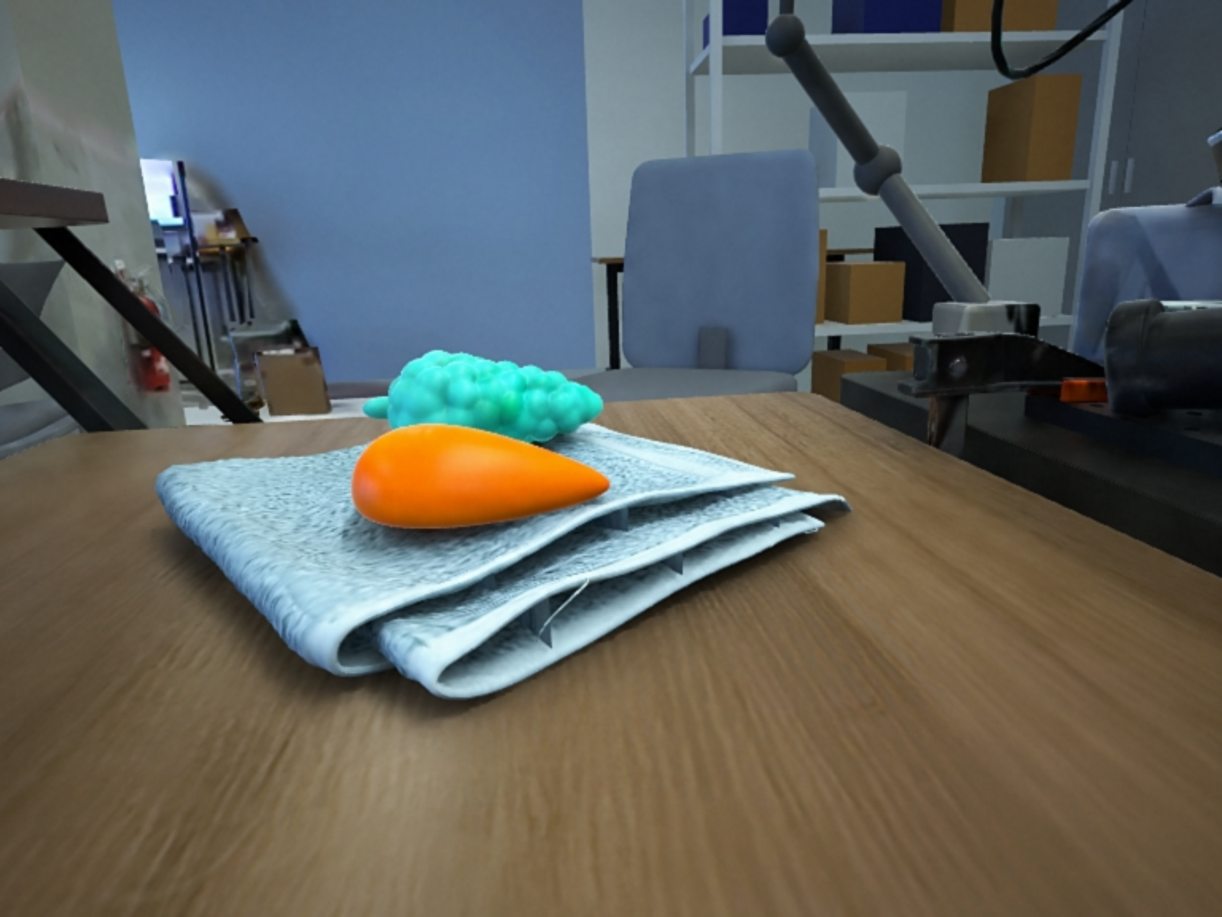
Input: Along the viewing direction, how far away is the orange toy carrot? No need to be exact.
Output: 22 cm
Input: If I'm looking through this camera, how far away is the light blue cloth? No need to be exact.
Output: 20 cm
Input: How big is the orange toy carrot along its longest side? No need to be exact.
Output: 7 cm
